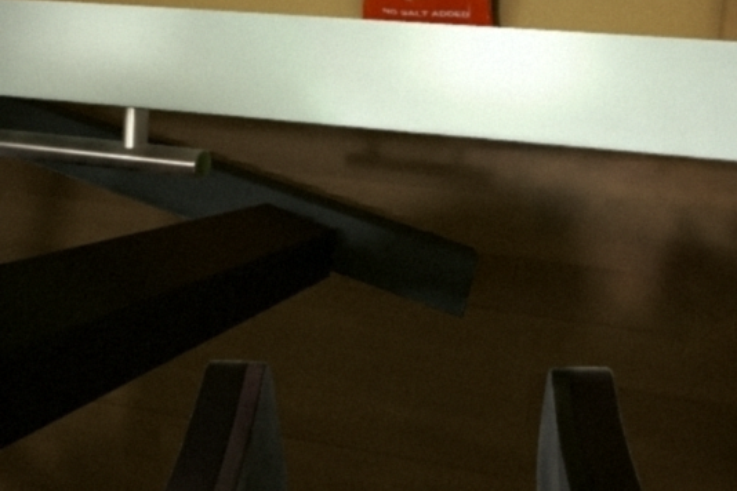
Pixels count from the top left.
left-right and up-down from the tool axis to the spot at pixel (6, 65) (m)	left 0.081 and up 0.016
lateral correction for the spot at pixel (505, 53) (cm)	right 1.4
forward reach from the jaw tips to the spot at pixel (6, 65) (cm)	7.8
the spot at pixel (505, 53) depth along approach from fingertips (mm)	59
